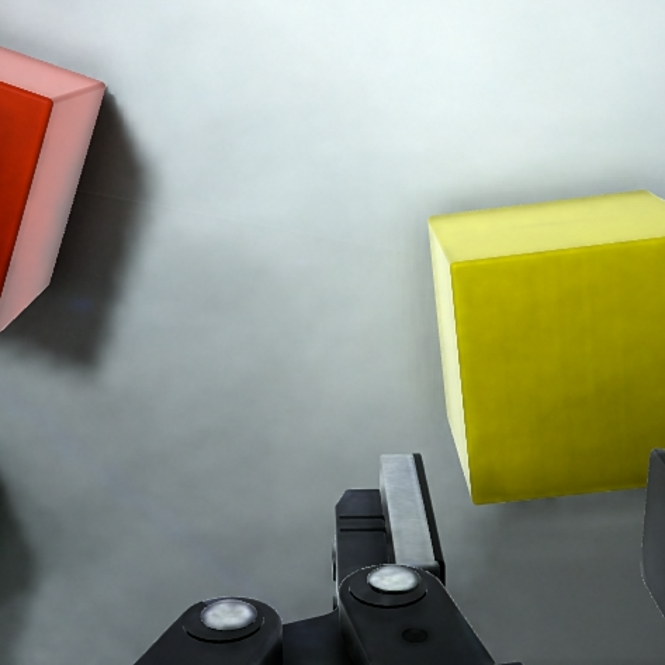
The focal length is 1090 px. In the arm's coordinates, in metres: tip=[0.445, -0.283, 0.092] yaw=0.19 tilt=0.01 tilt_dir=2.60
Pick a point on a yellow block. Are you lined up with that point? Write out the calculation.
Yellow block: at (571, 366)
Going straight down, the gripper lands at: (493, 413)
Offset right in the picture ~ 0.015 m
Offset up in the picture ~ 0.009 m
Picture right, in the arm's axes = (cos(yaw), sin(yaw)) = (cos(0.19), sin(0.19)) = (0.982, 0.189)
Picture up, in the arm's axes = (-sin(yaw), cos(yaw)) = (-0.189, 0.982)
Move = offset right * picture right + offset up * picture up = 0.015 * (0.982, 0.189) + 0.009 * (-0.189, 0.982) = (0.013, 0.012) m
Goal = tip + move = (0.445, -0.283) + (0.013, 0.012) = (0.458, -0.271) m
Length of the move = sqrt(0.013**2 + 0.012**2) = 0.018 m
Lined up (within 0.02 m)? 0.018 < 0.02, so yes
